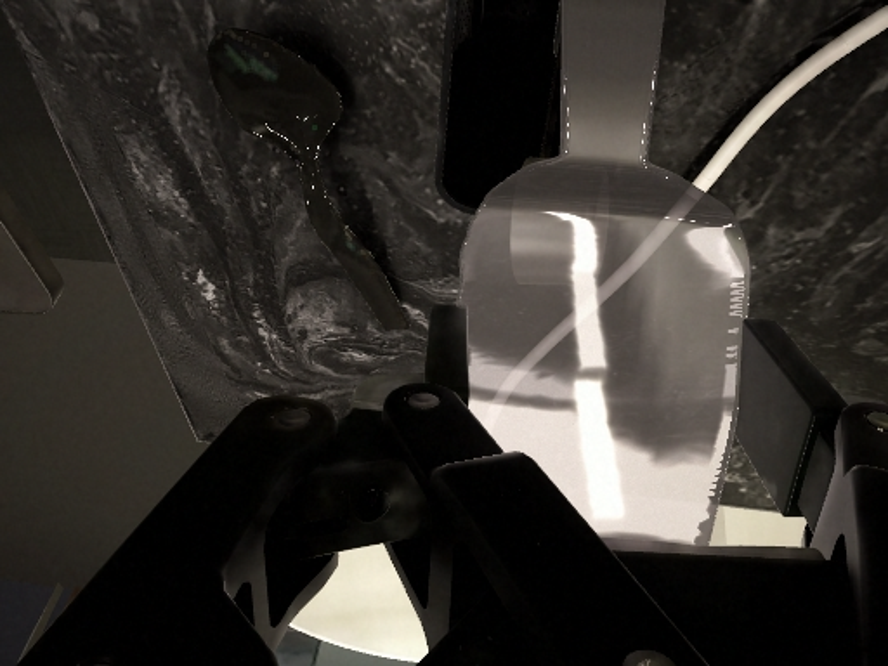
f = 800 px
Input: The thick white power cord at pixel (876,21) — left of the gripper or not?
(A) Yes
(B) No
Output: (B)
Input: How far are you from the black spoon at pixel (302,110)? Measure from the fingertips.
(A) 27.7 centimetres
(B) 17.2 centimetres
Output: (A)
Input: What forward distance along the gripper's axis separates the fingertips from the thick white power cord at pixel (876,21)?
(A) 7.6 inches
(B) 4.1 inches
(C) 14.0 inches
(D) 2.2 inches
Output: (A)
